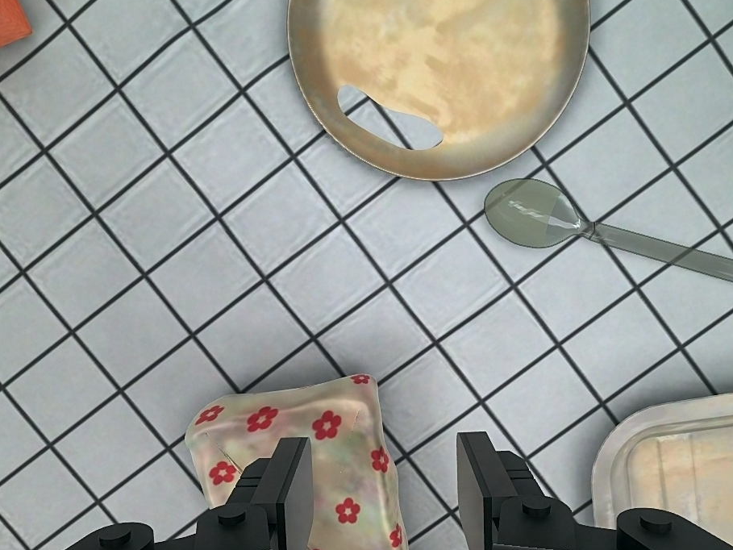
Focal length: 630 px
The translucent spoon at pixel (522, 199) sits 30.0 centimeters from the camera.
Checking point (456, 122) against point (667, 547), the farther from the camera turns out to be point (456, 122).
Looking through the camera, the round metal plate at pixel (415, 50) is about 29.4 centimeters away.
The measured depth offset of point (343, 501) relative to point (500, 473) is 16.0 centimeters.
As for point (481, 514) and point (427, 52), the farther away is point (427, 52).
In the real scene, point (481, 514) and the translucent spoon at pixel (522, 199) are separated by 20.4 centimeters, point to point.
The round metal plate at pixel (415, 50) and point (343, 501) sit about 21.0 centimeters from each other.
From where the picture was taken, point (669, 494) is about 31.3 centimeters away.
